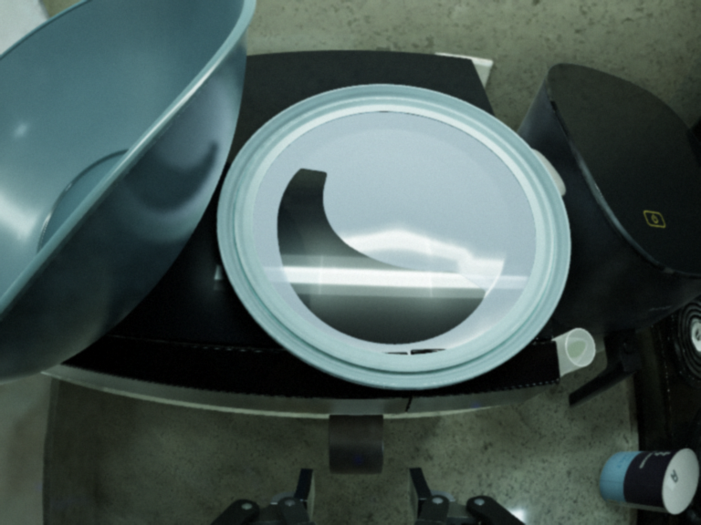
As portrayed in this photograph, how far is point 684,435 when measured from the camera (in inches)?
12.29

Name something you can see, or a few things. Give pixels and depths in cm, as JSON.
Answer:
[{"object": "canister", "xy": [679, 472], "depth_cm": 22.5}]

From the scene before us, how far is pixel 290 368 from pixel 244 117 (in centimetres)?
20.1

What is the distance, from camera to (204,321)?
0.179 m

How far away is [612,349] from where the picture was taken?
0.965ft

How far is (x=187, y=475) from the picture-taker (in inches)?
14.24

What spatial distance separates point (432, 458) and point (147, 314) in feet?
1.222

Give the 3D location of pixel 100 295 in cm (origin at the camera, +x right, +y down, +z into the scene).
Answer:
(-8.0, 1.1, 9.0)

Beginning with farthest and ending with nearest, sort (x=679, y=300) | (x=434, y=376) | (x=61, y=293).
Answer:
(x=679, y=300) → (x=434, y=376) → (x=61, y=293)

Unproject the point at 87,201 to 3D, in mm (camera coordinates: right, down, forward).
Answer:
(-61, -14, 63)

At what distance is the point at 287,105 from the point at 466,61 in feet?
0.631

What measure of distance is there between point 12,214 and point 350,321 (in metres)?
0.290

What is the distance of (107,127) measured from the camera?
0.228 meters

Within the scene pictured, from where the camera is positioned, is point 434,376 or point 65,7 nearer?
point 434,376

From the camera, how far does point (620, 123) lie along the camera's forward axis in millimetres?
242

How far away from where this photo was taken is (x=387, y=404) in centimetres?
16.5

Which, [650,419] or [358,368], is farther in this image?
[650,419]

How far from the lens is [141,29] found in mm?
191
